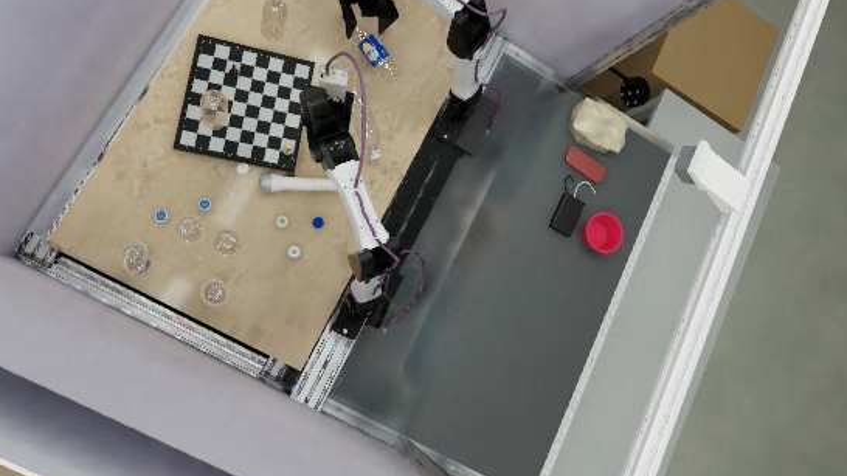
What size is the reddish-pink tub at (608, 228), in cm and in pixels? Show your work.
Real size ≈ 12.6 cm
Edge pixels: (580, 232), (622, 232)
Size in the image = 622 - 580 = 42 px
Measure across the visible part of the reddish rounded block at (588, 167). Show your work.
Real size ≈ 14.0 cm
Edge pixels: (566, 152), (603, 178)
Size in the image = √((603 - 566)² + (178 - 152)²) = 45 px
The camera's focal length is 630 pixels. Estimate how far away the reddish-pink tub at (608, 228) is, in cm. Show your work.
Distance = focal length × real size / size in the image = 630 × 12.6 / 42 = 189.0 cm
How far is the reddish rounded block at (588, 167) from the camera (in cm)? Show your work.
Distance = focal length × real size / size in the image = 630 × 14.0 / 45 = 196.0 cm
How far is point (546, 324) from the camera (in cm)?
183.3
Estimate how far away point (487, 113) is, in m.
1.859
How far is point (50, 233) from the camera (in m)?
1.553
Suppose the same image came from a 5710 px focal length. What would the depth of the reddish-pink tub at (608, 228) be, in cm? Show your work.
Distance = focal length × real size / size in the image = 5710 × 12.6 / 42 = 1713.0 cm
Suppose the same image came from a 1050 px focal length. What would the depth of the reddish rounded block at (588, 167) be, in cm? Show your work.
Distance = focal length × real size / size in the image = 1050 × 14.0 / 45 = 326.7 cm
